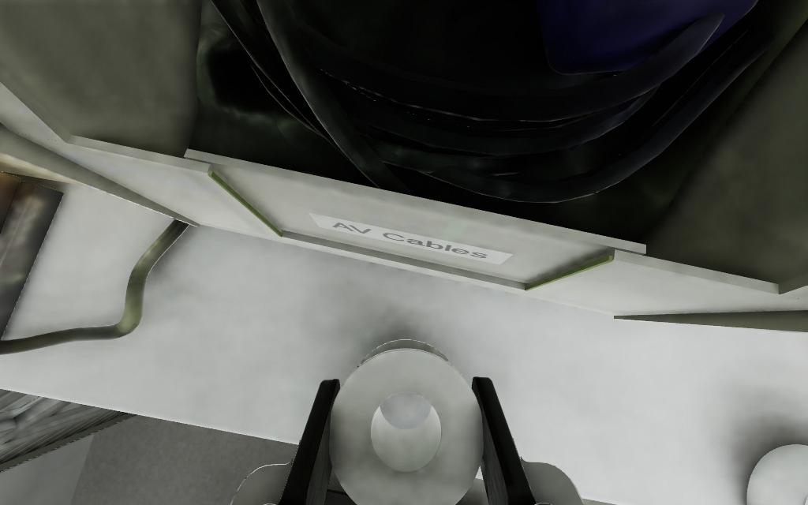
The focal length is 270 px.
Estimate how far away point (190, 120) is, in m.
0.099
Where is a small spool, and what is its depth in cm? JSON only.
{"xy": [411, 474], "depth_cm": 8.5}
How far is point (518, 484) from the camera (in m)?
0.067
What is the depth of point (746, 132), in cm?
7.4
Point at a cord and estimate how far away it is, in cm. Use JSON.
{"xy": [107, 332], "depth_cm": 11.8}
